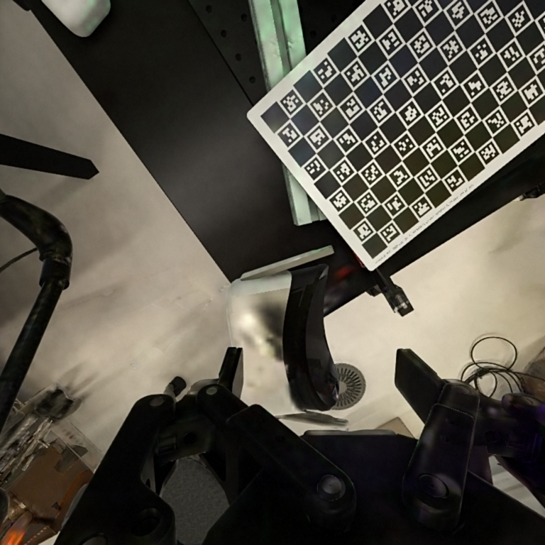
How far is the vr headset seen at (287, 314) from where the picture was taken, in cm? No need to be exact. Around 28 cm.
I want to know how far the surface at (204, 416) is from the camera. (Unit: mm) Looks like 103 mm.
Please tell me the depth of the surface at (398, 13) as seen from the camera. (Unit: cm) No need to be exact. I'd estimate 25 cm.
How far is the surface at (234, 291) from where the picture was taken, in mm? Roughly 287 mm from the viewpoint.
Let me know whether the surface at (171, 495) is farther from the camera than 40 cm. yes
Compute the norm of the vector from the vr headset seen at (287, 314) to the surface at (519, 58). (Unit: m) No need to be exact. It comes to 0.32 m.
